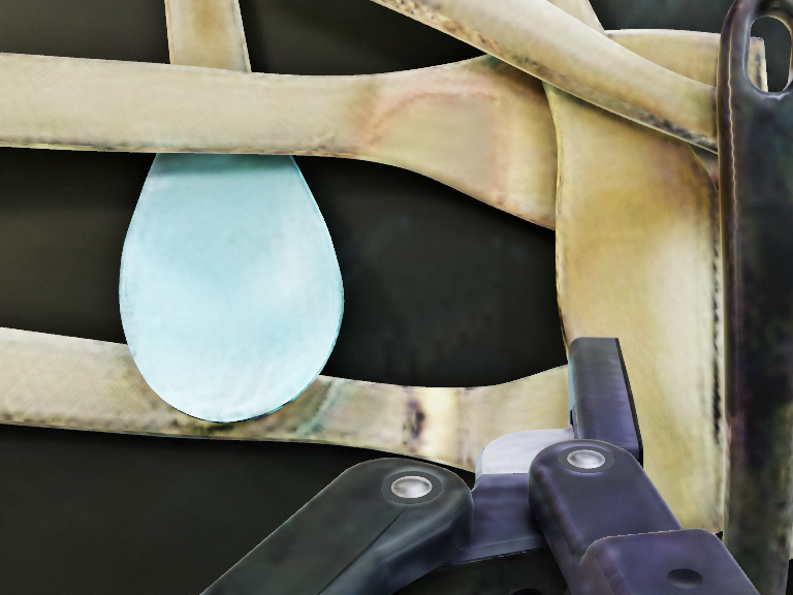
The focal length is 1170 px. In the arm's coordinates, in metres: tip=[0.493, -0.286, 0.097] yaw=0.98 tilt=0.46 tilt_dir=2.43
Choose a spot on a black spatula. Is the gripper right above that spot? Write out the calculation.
Black spatula: at (761, 178)
Where the gripper would land: (603, 413)
Error right in the image: about 0.038 m
Error up in the image: about 0.063 m
Image right, in the arm's axes = (cos(yaw), sin(yaw)) = (cos(0.98), sin(0.98)) = (0.557, 0.830)
Image up, in the arm's axes = (-sin(yaw), cos(yaw)) = (-0.830, 0.557)
Move = error right * image right + error up * image up = 0.038 * (0.557, 0.830) + 0.063 * (-0.830, 0.557) = (-0.031, 0.067) m
Target = tip + move = (0.493, -0.286) + (-0.031, 0.067) = (0.462, -0.219) m
Distance to move = sqrt((-0.031)^2 + 0.067^2) = 0.074 m
Lined up (within 0.02 m)? 0.074 >= 0.02, so no
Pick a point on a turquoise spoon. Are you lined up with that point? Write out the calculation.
Turquoise spoon: at (193, 283)
Where the gripper would land: (603, 413)
Error right in the image: about -0.111 m
Error up in the image: about 0.033 m
Image right, in the arm's axes = (cos(yaw), sin(yaw)) = (cos(0.98), sin(0.98)) = (0.557, 0.830)
Image up, in the arm's axes = (-sin(yaw), cos(yaw)) = (-0.830, 0.557)
Move = error right * image right + error up * image up = -0.111 * (0.557, 0.830) + 0.033 * (-0.830, 0.557) = (-0.089, -0.074) m
Target = tip + move = (0.493, -0.286) + (-0.089, -0.074) = (0.404, -0.360) m
Distance to move = sqrt((-0.089)^2 + (-0.074)^2) = 0.116 m
Lined up (within 0.02 m)? 0.116 >= 0.02, so no
